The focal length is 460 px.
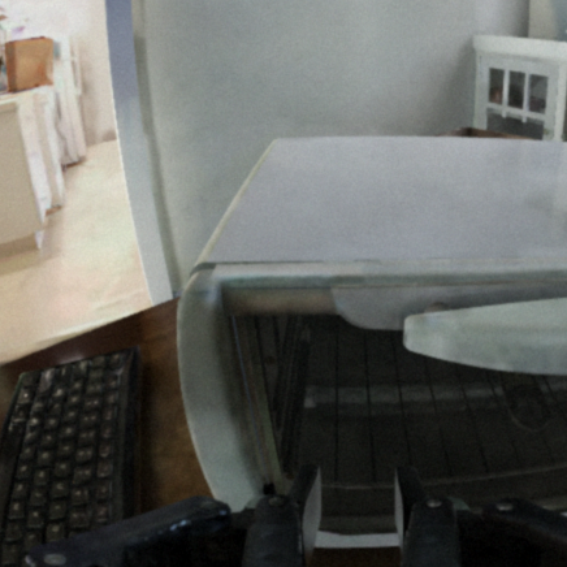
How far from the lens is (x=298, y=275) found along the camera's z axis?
0.160 meters

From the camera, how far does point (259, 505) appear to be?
0.116 meters

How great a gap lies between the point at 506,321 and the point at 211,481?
0.157 meters

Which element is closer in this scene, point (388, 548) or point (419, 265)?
point (419, 265)

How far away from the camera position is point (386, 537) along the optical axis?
230 mm

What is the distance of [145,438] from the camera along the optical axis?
0.360 meters

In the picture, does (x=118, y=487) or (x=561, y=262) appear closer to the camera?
(x=561, y=262)

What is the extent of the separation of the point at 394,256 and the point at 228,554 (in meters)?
0.114

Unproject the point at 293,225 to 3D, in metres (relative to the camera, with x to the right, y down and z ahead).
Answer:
(0.004, -0.024, 0.195)

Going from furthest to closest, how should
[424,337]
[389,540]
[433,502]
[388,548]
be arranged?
1. [388,548]
2. [389,540]
3. [424,337]
4. [433,502]

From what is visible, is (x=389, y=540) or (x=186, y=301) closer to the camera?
(x=186, y=301)

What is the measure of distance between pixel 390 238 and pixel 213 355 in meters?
0.081

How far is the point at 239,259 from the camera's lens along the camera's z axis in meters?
0.172

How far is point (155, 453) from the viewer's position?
346 mm

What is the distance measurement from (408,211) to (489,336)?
8.5 centimetres

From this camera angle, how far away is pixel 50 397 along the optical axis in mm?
385

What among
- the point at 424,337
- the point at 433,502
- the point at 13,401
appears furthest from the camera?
the point at 13,401

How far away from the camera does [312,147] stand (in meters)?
0.308

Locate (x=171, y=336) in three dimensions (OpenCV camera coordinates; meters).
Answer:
(-0.120, 0.056, 0.483)

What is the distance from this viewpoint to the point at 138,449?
1.105 ft

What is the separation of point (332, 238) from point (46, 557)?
14.6 centimetres

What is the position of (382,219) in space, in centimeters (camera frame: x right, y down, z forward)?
(4.3, -2.8, 19.3)
